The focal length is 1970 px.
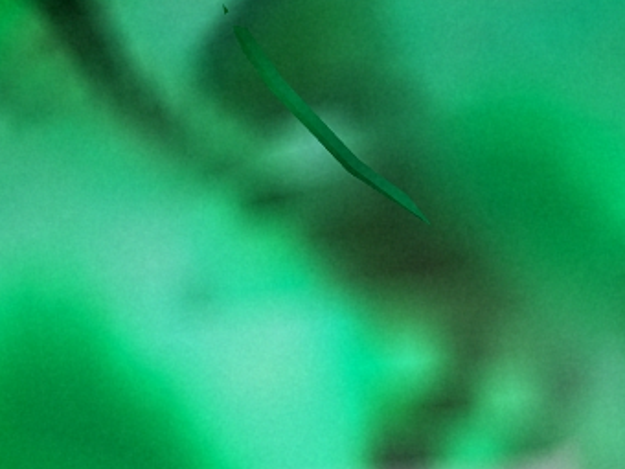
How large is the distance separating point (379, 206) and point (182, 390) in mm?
27

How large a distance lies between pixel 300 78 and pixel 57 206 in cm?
2.8

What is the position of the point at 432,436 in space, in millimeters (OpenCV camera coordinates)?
(12, 20, 194)

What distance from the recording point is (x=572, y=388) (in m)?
0.20

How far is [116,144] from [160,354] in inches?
0.83

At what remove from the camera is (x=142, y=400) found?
191 mm

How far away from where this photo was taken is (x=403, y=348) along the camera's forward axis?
0.20 meters

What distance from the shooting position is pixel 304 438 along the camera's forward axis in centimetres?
19.3

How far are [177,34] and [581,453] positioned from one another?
5.7 centimetres

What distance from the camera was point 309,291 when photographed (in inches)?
7.73

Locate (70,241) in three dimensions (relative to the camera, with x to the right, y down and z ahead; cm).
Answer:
(-2.4, 0.1, 19.1)

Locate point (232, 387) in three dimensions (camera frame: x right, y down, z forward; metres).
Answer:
(-0.008, 0.015, 0.193)

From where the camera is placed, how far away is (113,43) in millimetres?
190

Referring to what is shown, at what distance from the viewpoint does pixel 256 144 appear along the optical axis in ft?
0.65

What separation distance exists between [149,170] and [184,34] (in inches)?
0.55

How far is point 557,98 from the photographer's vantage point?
198 millimetres

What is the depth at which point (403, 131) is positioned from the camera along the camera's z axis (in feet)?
0.65

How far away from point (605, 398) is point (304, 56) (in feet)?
0.15
